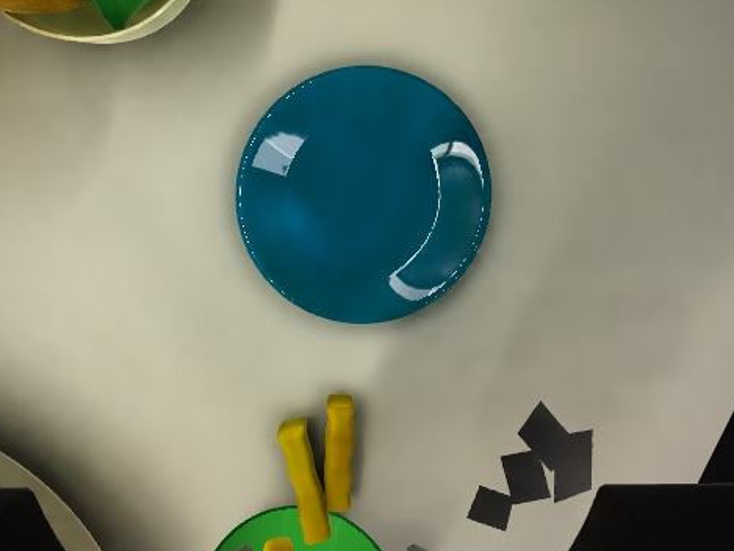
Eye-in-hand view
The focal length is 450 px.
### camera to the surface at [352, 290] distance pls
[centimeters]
18.3 centimeters

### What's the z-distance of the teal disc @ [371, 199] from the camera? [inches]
7.1 inches

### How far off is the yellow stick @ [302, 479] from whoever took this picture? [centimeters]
18.8 centimeters

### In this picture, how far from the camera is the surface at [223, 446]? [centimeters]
19.7 centimeters

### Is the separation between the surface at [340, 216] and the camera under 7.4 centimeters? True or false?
false

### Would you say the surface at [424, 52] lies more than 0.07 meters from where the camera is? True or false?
true

